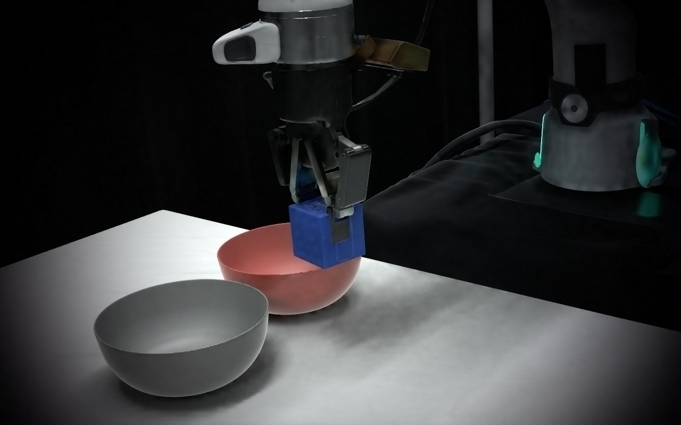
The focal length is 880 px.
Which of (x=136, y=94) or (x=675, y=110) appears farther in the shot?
(x=675, y=110)

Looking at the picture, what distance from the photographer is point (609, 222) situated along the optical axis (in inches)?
43.16

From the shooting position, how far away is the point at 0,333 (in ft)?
3.324

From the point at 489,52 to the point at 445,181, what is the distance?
1.153 meters

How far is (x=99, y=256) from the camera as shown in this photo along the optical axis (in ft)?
4.055

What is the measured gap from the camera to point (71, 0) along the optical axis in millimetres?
1464

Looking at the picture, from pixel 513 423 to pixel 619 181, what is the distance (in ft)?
1.656

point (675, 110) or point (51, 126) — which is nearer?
point (51, 126)

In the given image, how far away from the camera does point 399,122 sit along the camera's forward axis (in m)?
2.230

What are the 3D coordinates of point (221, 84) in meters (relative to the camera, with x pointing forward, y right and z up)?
(1.717, -0.232, 0.250)

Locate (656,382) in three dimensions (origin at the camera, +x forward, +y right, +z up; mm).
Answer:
(819, 294, -159)

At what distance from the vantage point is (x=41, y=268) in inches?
47.50

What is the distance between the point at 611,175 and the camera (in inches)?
45.83

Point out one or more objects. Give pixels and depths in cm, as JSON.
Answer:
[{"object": "grey bowl", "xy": [155, 337], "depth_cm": 93.5}, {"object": "cable", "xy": [522, 122], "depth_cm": 147.2}, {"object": "blue cube", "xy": [313, 214], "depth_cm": 86.4}]

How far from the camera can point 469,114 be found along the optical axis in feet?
8.102

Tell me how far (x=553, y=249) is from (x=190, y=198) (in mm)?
900

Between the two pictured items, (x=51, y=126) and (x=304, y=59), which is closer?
(x=304, y=59)

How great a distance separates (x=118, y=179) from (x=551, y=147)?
786mm
